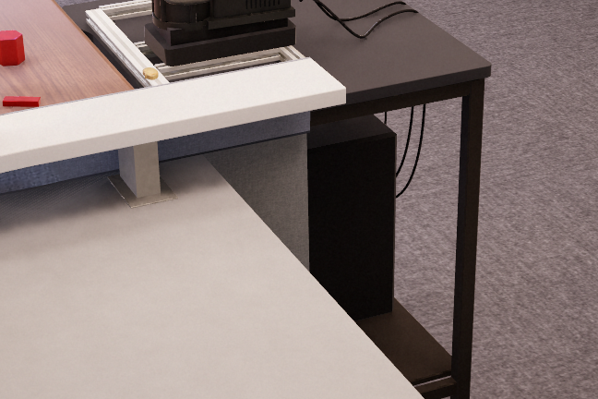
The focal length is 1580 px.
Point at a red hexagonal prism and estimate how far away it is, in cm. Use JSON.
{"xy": [13, 56], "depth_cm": 224.5}
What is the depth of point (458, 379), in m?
2.56
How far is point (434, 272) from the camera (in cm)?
315.7
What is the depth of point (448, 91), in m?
2.29
